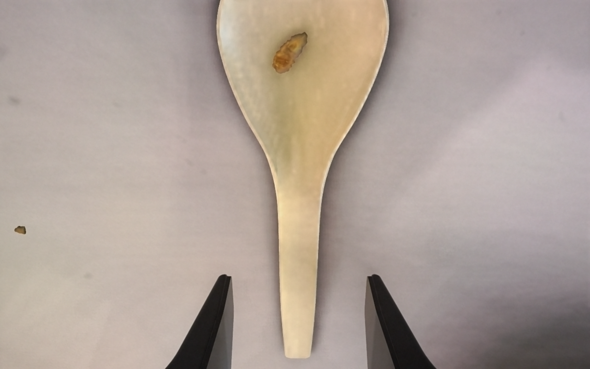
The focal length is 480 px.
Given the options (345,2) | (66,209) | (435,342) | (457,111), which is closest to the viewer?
(345,2)

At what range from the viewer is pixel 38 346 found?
0.186 metres

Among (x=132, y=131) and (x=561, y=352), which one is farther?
(x=561, y=352)

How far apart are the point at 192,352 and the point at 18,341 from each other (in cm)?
13.1

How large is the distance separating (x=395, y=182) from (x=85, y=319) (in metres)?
0.124

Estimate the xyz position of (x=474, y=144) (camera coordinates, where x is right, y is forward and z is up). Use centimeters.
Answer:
(4.8, 12.7, 1.1)

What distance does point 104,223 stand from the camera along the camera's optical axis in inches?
5.75

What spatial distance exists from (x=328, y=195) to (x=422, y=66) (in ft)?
0.148

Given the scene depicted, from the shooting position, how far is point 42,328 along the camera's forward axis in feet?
0.587

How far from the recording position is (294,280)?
147mm

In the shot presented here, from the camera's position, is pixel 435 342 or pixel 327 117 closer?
pixel 327 117

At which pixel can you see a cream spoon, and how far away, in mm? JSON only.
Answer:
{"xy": [298, 45], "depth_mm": 106}

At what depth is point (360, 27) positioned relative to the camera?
10.2 cm

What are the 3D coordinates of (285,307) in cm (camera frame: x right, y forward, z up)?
(-0.3, 15.8, -4.1)

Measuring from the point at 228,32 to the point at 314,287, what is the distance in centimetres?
8.3

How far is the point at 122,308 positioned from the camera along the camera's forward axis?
171mm

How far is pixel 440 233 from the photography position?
0.147 m

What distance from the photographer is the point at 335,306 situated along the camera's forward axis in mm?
168
